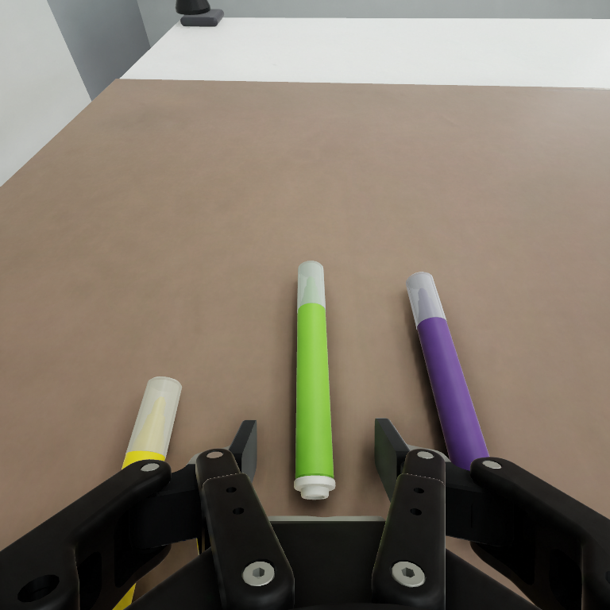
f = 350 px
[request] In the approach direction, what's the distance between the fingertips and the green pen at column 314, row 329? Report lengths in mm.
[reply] About 24 mm
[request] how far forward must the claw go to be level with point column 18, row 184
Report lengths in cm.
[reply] About 14.2 cm
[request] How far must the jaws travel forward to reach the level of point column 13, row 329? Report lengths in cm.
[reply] About 4.6 cm
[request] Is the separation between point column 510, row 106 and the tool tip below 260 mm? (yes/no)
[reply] No
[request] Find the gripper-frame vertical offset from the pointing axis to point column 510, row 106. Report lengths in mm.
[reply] 275 mm up
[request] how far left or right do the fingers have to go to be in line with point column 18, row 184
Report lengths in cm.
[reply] 24.9 cm left
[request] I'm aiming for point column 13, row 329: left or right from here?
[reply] Left
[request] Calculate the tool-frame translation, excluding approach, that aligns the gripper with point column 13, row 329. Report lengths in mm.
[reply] 175 mm left, then 45 mm up
